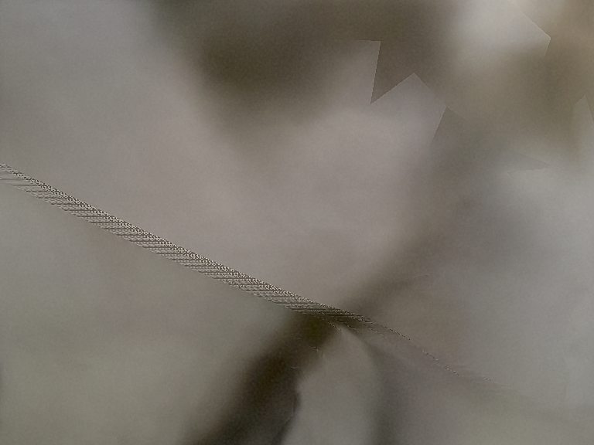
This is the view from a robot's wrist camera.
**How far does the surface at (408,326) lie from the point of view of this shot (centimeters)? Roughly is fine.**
It's about 4cm away.

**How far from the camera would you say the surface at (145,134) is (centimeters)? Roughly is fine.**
3cm or so.

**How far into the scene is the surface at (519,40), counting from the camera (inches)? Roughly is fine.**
Estimated at 1in.

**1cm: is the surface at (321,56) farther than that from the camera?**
Yes.

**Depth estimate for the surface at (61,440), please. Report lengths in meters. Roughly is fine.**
The depth is 0.06m.

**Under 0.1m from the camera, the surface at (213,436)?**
Yes.

